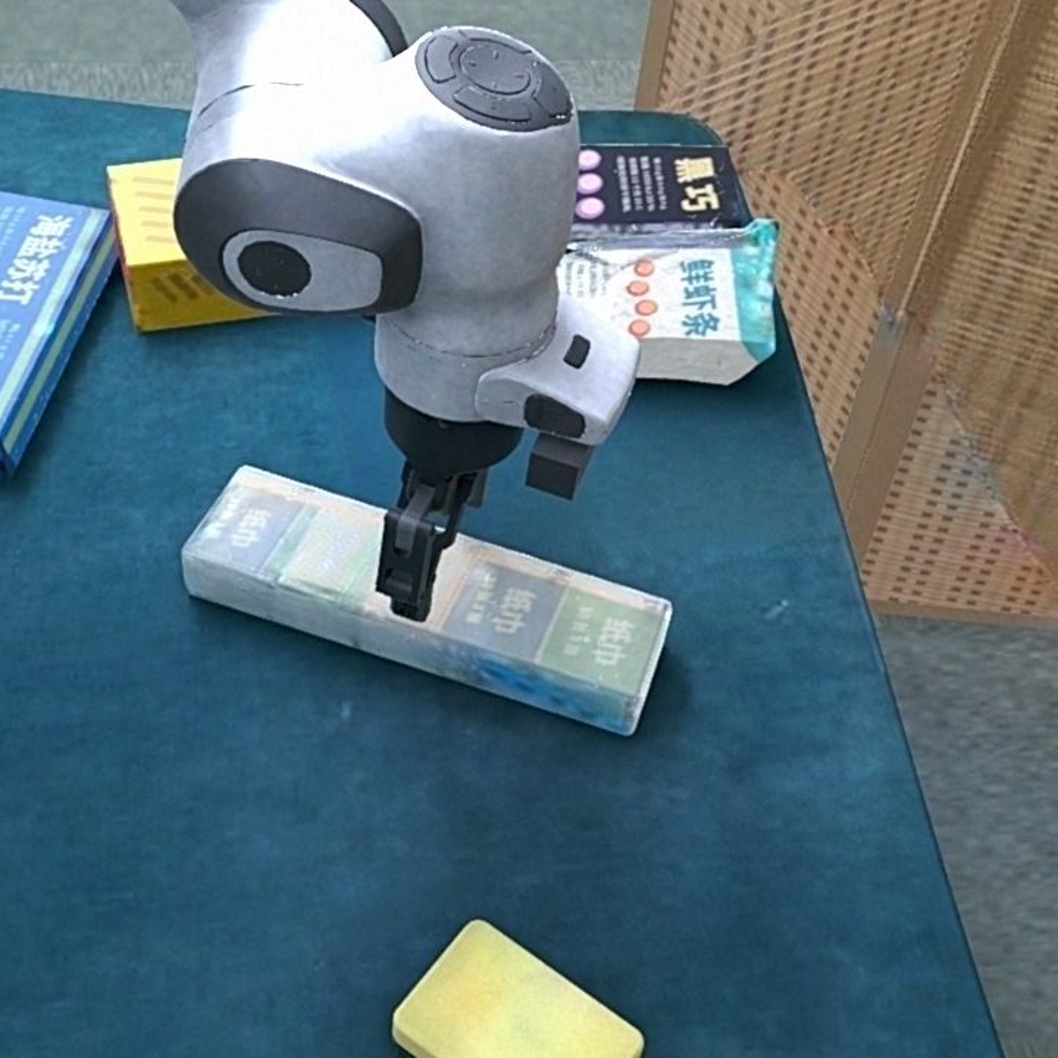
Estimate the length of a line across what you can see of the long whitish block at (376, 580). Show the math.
Actual size ≈ 28.3 cm
Endpoints: (199, 523), (653, 670)
Size in pixels = sqrt((653 - 199)^2 + (670 - 523)^2) = 477 px
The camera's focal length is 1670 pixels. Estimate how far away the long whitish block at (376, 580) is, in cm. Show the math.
Depth = focal length * actual size / size in pixels = 1670 * 28.3 / 477 = 99.1 cm
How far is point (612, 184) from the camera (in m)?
1.20
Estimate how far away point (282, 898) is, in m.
0.89
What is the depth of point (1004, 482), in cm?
171.3
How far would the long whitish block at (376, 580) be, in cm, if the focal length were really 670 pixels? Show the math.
Depth = focal length * actual size / size in pixels = 670 * 28.3 / 477 = 39.8 cm
